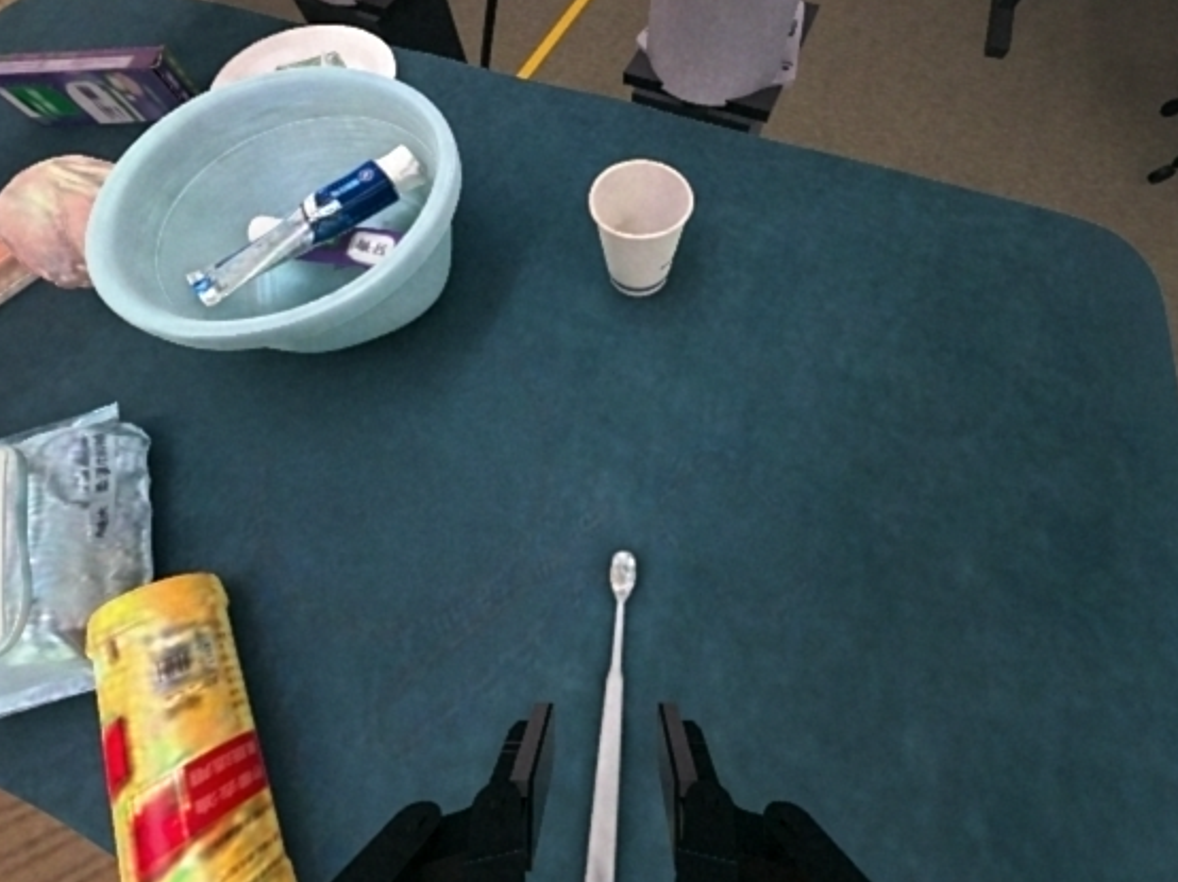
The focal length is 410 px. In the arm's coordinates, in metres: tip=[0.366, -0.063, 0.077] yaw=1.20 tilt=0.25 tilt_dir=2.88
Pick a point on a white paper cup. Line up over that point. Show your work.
White paper cup: pixel (645, 241)
Spot straight below the gripper: (614, 653)
Error right in the image ~ 0.024 m
Error up in the image ~ 0.267 m
Image right, in the arm's axes = (cos(yaw), sin(yaw)) = (cos(1.20), sin(1.20)) = (0.362, 0.932)
Image up, in the arm's axes = (-sin(yaw), cos(yaw)) = (-0.932, 0.362)
Move = error right * image right + error up * image up = 0.024 * (0.362, 0.932) + 0.267 * (-0.932, 0.362) = (-0.240, 0.119) m
Target = tip + move = (0.366, -0.063) + (-0.240, 0.119) = (0.126, 0.056) m
Length of the move = sqrt((-0.240)**2 + 0.119**2) = 0.268 m
Lined up before moving (within 0.02 m)? 0.268 >= 0.02, so no
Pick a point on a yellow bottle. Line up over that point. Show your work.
Yellow bottle: pixel (154, 642)
Spot straight below the gripper: (614, 653)
Error right in the image ~ -0.259 m
Error up in the image ~ 0.013 m
Image right, in the arm's axes = (cos(yaw), sin(yaw)) = (cos(1.20), sin(1.20)) = (0.362, 0.932)
Image up, in the arm's axes = (-sin(yaw), cos(yaw)) = (-0.932, 0.362)
Move = error right * image right + error up * image up = -0.259 * (0.362, 0.932) + 0.013 * (-0.932, 0.362) = (-0.106, -0.237) m
Target = tip + move = (0.366, -0.063) + (-0.106, -0.237) = (0.260, -0.300) m
Length of the move = sqrt((-0.106)**2 + (-0.237)**2) = 0.260 m
Lined up before moving (within 0.02 m)? 0.260 >= 0.02, so no
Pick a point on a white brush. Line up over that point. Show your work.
White brush: pixel (607, 815)
Spot straight below the gripper: (614, 653)
Error right in the image ~ -0.005 m
Error up in the image ~ -0.079 m
Image right, in the arm's axes = (cos(yaw), sin(yaw)) = (cos(1.20), sin(1.20)) = (0.362, 0.932)
Image up, in the arm's axes = (-sin(yaw), cos(yaw)) = (-0.932, 0.362)
Move = error right * image right + error up * image up = -0.005 * (0.362, 0.932) + (-0.079) * (-0.932, 0.362) = (0.072, -0.033) m
Target = tip + move = (0.366, -0.063) + (0.072, -0.033) = (0.438, -0.096) m
Length of the move = sqrt(0.072**2 + (-0.033)**2) = 0.079 m
Lined up before moving (within 0.02 m)? 0.079 >= 0.02, so no
